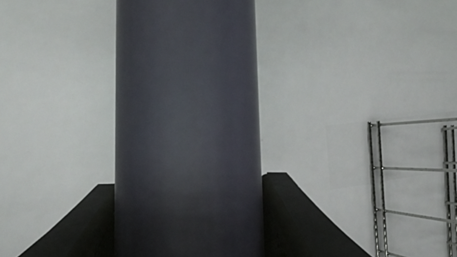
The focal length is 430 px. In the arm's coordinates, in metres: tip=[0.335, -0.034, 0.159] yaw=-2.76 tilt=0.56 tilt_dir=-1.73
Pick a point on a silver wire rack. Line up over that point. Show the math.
Silver wire rack: at (452, 134)
Where the gripper would land: (109, 166)
Offset right in the picture ≈ 0.297 m
Offset up in the picture ≈ 0.025 m
Picture right, in the arm's axes = (cos(yaw), sin(yaw)) = (cos(-2.76), sin(-2.76)) = (-0.928, -0.372)
Picture up, in the arm's axes = (-sin(yaw), cos(yaw)) = (0.372, -0.928)
Move = offset right × picture right + offset up × picture up = 0.297 × (-0.928, -0.372) + 0.025 × (0.372, -0.928) = (-0.266, -0.134) m
Goal = tip + move = (0.335, -0.034) + (-0.266, -0.134) = (0.069, -0.168) m
Distance to move = √((-0.266)² + (-0.134)²) = 0.298 m
Lined up before the move (within 0.02 m)? 0.298 ≥ 0.02, so no
